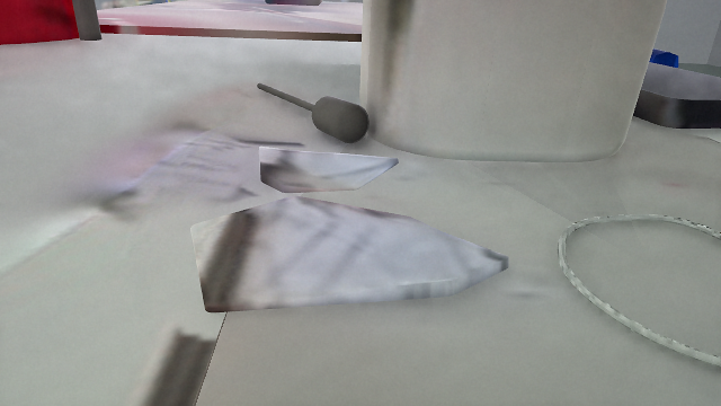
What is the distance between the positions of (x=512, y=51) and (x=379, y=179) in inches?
2.21

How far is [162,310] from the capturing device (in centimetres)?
8.7

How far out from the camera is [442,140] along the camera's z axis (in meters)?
0.16

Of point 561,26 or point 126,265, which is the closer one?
point 126,265

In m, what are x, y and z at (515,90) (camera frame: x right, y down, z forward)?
(0.049, -0.035, 0.155)

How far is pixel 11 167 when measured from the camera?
0.476ft

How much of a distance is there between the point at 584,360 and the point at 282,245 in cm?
6.3

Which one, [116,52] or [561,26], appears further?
[116,52]

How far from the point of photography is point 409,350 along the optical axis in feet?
0.26

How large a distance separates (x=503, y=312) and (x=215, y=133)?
134 mm

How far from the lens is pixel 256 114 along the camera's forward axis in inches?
8.45

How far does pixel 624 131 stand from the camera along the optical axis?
173 mm

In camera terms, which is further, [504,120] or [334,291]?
[504,120]

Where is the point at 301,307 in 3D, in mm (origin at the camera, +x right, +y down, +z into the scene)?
(-11, 19, 89)

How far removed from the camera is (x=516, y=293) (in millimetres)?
95

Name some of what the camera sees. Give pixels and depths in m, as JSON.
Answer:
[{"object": "white scrap", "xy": [383, 256], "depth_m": 0.105}, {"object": "dark grey screwdriver", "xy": [330, 117], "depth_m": 0.175}]

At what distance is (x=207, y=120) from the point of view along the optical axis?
0.20 metres

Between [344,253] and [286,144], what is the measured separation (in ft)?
0.27
